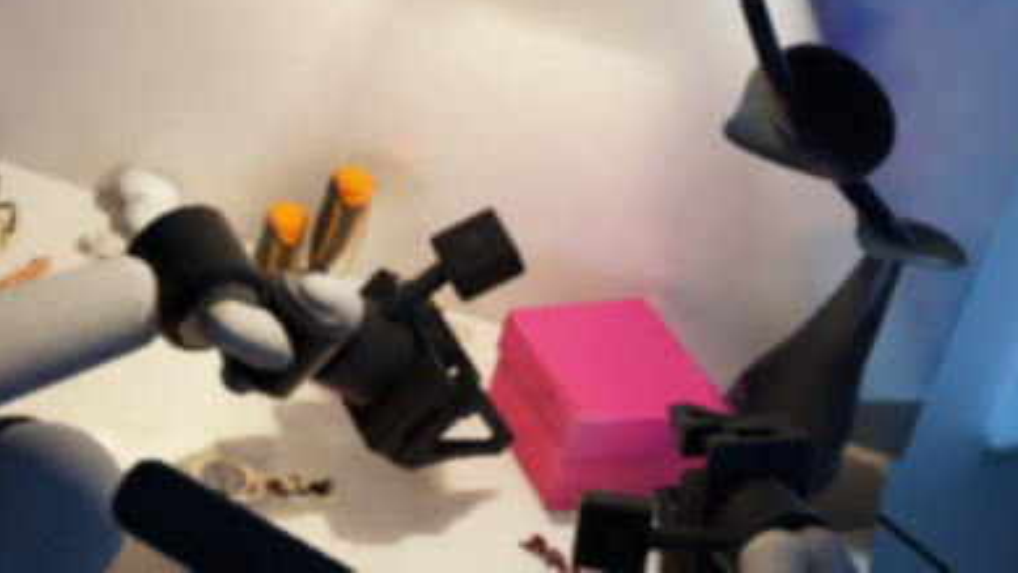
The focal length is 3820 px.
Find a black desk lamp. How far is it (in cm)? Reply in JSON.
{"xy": [815, 380], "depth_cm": 227.0}
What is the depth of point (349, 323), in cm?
214.8
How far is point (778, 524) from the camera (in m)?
2.103
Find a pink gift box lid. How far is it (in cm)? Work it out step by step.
Position in the image: (561, 367)
Edges: (559, 306), (660, 455)
Apparent size = √((660 − 559)² + (455 − 306)²) = 180 px
Real size ≈ 11.3 cm
Depth = focal length × real size ÷ apparent size = 3820 × 11.3 ÷ 180 = 239.8 cm
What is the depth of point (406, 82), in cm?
232.1
